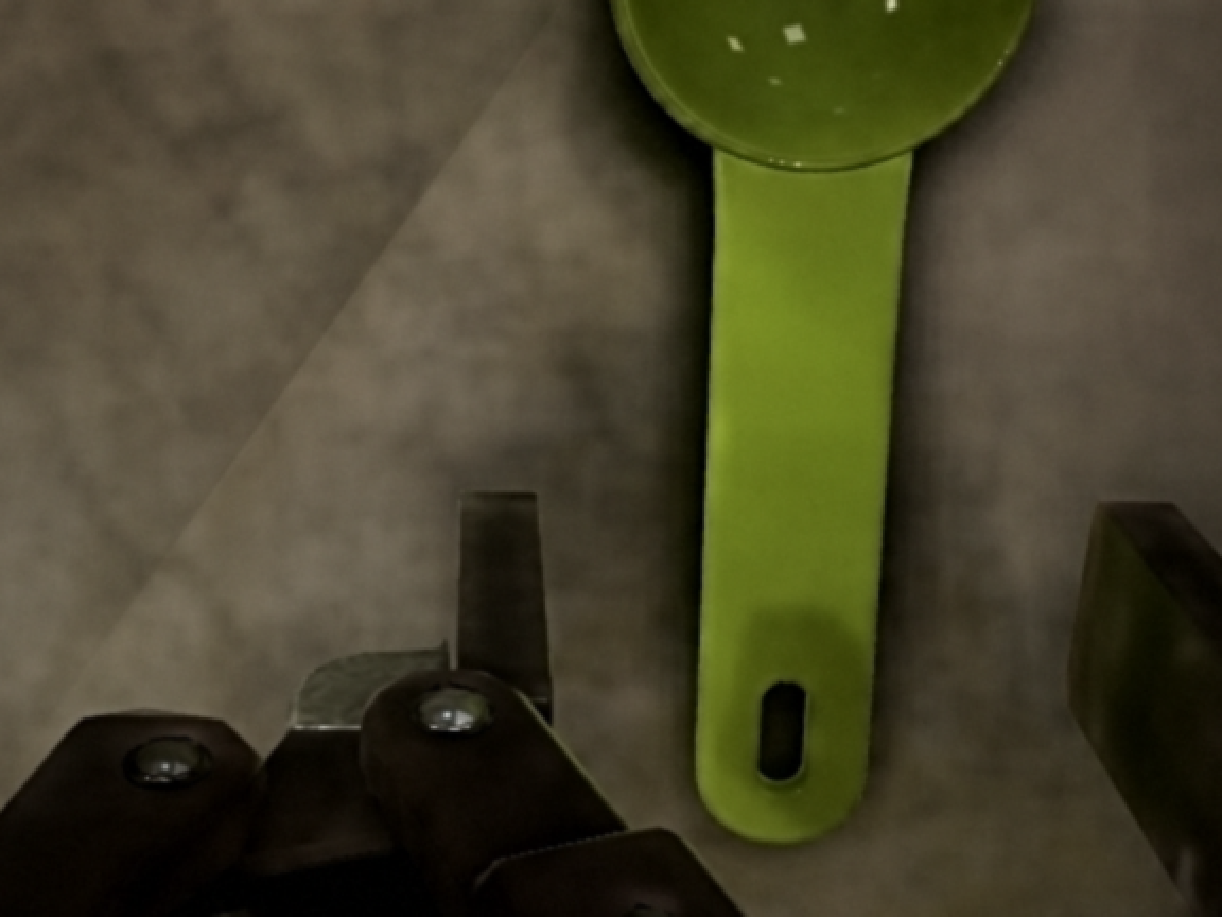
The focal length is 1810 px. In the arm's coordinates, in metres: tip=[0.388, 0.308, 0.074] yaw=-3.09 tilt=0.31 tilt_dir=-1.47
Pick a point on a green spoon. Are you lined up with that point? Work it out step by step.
Green spoon: at (794, 266)
Spot straight below the gripper: (755, 536)
Error right in the picture: about 0.001 m
Error up in the picture: about 0.028 m
Picture right, in the arm's axes = (cos(yaw), sin(yaw)) = (cos(-3.09), sin(-3.09)) = (-0.999, -0.052)
Picture up, in the arm's axes = (-sin(yaw), cos(yaw)) = (0.052, -0.999)
Move = error right * picture right + error up * picture up = 0.001 * (-0.999, -0.052) + 0.028 * (0.052, -0.999) = (0.000, -0.028) m
Goal = tip + move = (0.388, 0.308) + (0.000, -0.028) = (0.388, 0.280) m
Distance to move = sqrt(0.000^2 + (-0.028)^2) = 0.028 m
Lined up (within 0.02 m)? 0.028 >= 0.02, so no
